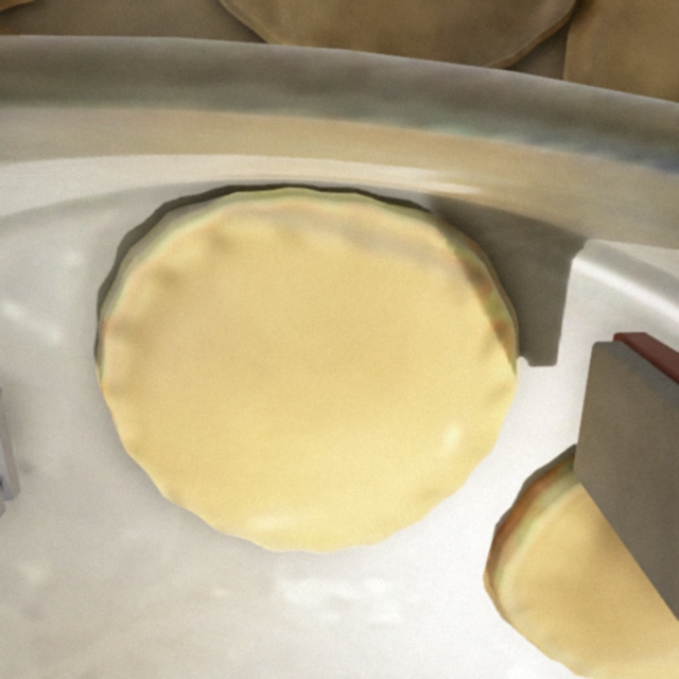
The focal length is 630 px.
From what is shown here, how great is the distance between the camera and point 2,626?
0.100 meters

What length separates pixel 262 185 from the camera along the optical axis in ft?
0.247

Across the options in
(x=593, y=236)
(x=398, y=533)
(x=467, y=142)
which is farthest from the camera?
(x=398, y=533)

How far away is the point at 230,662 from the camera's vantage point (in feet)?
0.345

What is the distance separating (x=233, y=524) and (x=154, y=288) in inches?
1.42

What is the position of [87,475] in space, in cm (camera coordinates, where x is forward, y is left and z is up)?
(9.1, 3.7, -2.0)

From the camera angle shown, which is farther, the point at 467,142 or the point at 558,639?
the point at 558,639

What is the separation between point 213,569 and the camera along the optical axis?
0.098m

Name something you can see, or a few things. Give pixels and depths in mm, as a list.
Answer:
- yellow pastry (371, 341): 76 mm

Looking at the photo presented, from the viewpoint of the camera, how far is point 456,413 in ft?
0.275

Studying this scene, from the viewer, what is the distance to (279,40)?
85mm

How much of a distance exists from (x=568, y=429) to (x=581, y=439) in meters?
0.016

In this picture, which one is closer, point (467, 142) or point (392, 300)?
point (467, 142)

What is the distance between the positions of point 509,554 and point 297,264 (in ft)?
0.183

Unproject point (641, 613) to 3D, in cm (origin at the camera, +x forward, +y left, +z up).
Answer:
(9.3, -4.5, -4.1)

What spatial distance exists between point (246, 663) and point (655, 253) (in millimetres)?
89

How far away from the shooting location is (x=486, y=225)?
0.080 m

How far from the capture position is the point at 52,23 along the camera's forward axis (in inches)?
3.43
